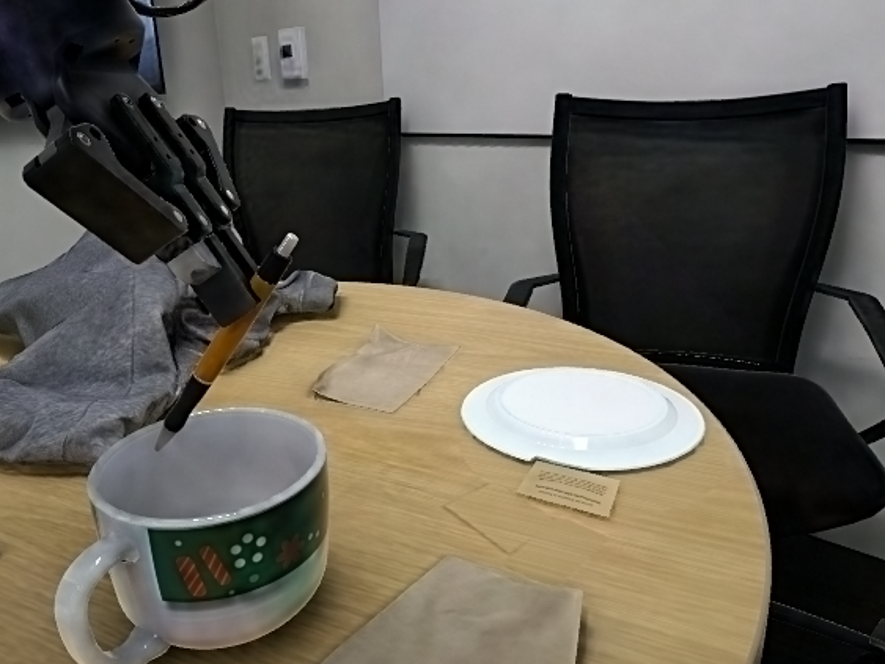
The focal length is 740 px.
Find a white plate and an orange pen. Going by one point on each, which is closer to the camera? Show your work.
White plate: at (627, 413), depth ≈ 57.2 cm
Orange pen: at (268, 285), depth ≈ 33.6 cm
Compare the depths: 33.6 < 57.2
Closer to the camera: orange pen
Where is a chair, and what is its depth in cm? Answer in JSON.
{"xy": [687, 199], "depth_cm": 125.3}
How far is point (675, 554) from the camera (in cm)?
42.7
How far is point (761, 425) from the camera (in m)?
1.029
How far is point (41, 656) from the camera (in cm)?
37.6
